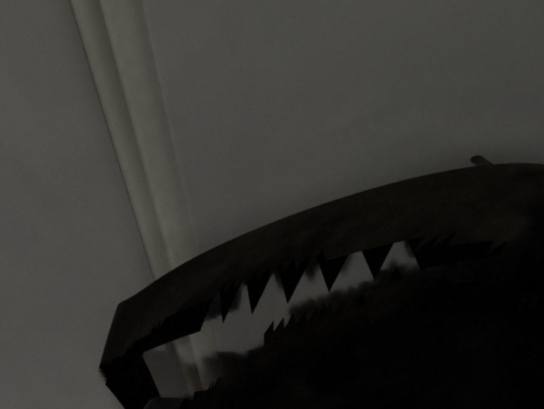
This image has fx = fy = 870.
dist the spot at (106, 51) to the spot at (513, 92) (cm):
6.5
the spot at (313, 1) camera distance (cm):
11.9
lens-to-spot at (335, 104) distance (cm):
13.5
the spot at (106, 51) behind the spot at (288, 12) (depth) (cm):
2.1
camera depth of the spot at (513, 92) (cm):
12.9
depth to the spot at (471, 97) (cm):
13.1
